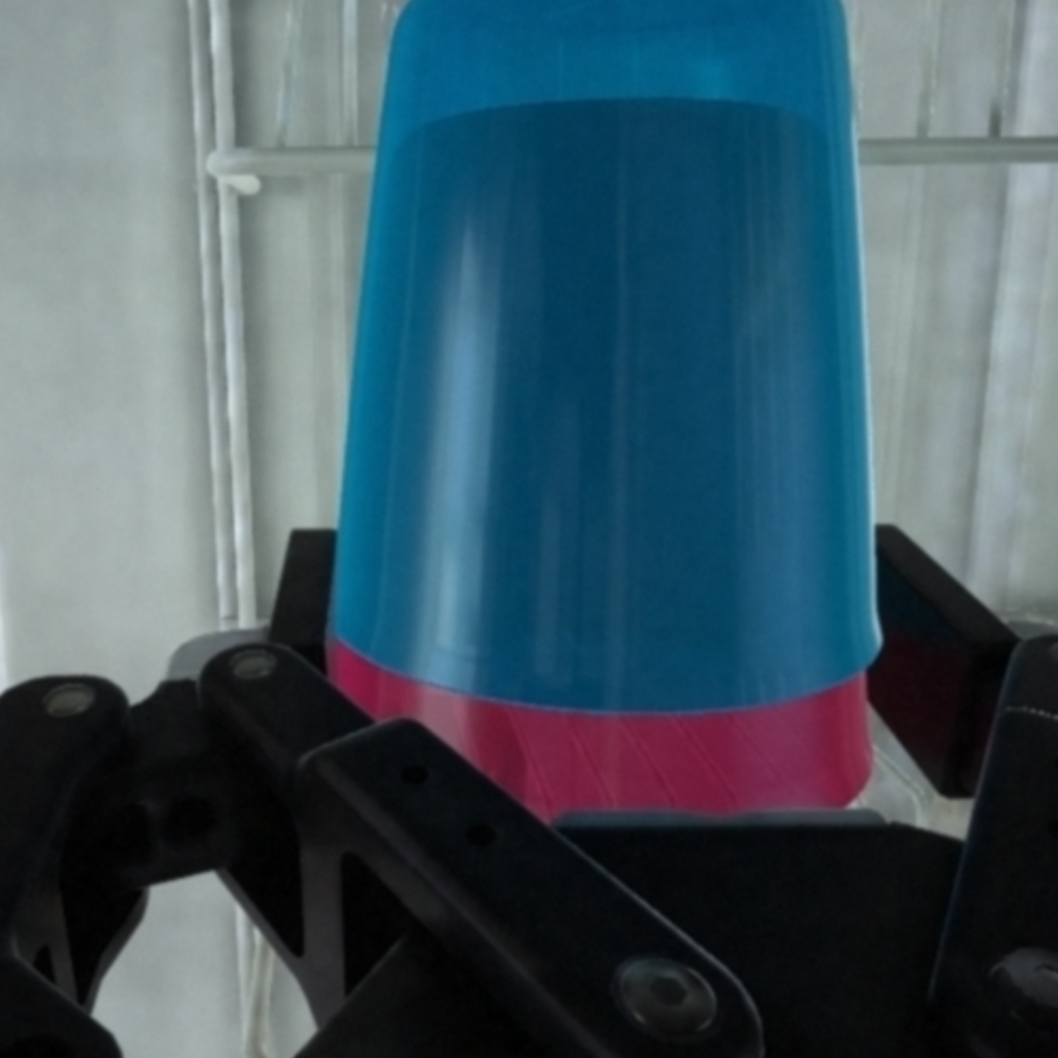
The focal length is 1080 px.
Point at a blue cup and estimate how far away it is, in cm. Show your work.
Pixel: (529, 414)
Edges: (356, 326), (865, 326)
Size in the image = 865 − 356 = 509 px
Real size ≈ 6.1 cm
Distance from the camera = focal length × real size ÷ size in the image = 1080 × 6.1 ÷ 509 = 12.9 cm
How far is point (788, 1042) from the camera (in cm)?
7.3
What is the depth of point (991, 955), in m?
0.073
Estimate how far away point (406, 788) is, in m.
0.089
